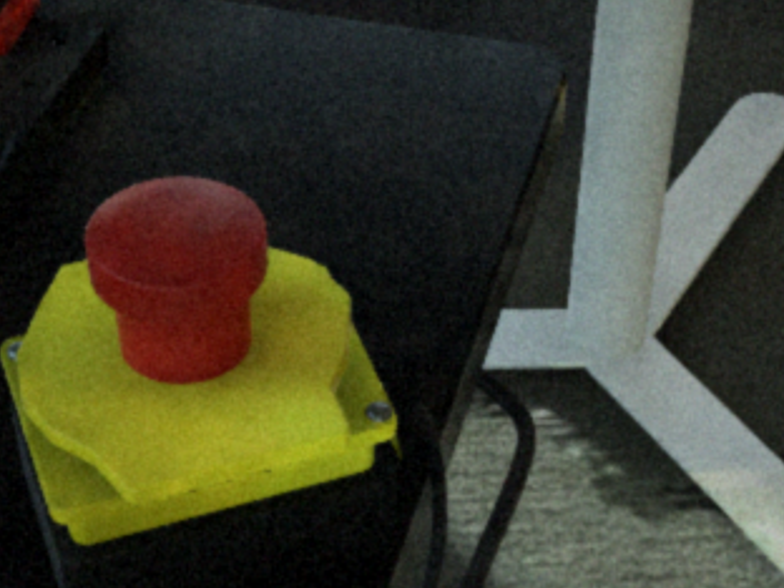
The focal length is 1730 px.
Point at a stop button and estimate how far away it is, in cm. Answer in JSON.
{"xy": [194, 365], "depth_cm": 37.7}
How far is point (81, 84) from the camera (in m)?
0.557
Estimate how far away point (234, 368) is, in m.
0.384
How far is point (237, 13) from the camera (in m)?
0.596
